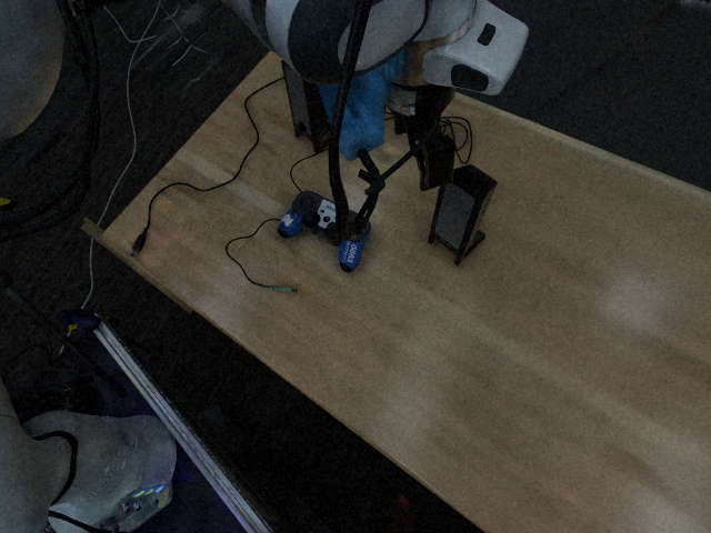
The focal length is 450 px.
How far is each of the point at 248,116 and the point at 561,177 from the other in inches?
22.88

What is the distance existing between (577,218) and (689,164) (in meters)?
1.482

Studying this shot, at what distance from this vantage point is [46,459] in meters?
0.449

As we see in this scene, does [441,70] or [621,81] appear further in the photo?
[621,81]

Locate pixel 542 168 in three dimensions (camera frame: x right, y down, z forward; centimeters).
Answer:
(30.5, -16.1, 76.0)

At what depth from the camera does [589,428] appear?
602mm

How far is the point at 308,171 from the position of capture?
0.813 metres

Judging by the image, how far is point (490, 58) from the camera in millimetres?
368

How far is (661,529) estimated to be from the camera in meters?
0.552

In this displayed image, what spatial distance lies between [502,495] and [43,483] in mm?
522

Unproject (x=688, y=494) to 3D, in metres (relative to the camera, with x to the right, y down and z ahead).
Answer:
(0.395, 0.272, 0.563)

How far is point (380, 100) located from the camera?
1.325ft

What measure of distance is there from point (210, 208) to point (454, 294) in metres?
0.454

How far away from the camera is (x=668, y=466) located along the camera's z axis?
0.577 metres

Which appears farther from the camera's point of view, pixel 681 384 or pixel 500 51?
pixel 681 384

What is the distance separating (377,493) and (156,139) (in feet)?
6.134

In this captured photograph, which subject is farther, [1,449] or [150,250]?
[150,250]

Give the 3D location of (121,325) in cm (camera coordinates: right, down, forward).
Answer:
(-96.0, 24.4, 179.4)

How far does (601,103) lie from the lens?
6.489 feet

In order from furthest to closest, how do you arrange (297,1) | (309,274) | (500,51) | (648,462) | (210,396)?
(210,396) > (309,274) > (648,462) > (500,51) > (297,1)

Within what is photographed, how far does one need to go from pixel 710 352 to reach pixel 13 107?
77.6 centimetres

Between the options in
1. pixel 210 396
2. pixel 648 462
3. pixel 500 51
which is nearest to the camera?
pixel 500 51

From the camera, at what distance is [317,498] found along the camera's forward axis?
1.474m
